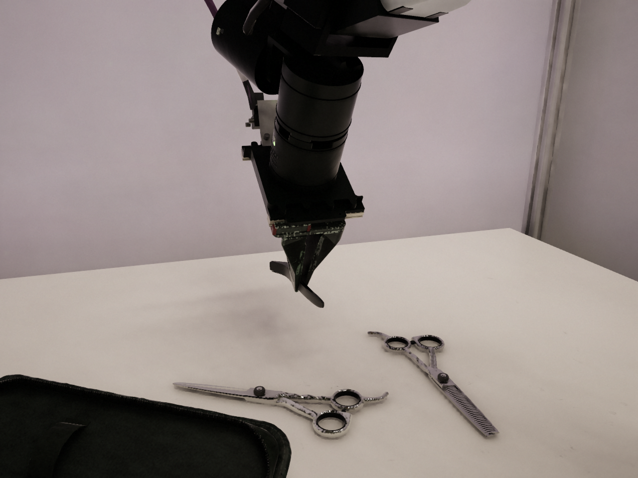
From where the picture was taken, the silver thinning scissors located at (457, 398) is about 17.2 inches away.
Of the spot at (76, 348) and the spot at (333, 26), the one nearer the lens is the spot at (333, 26).
In the real scene, the silver thinning scissors located at (457, 398) and the spot at (76, 348) are separated by 13.6 inches, point to point.
From where the picture was taken, the spot at (456, 445) is about 15.3 inches away.
Relative to the camera, the spot at (128, 462) sits at a depth of 12.9 inches.
The 3D distance between the spot at (333, 26) and the spot at (284, 348) comes to 11.7 inches.
The spot at (586, 269) is at a depth of 28.8 inches.
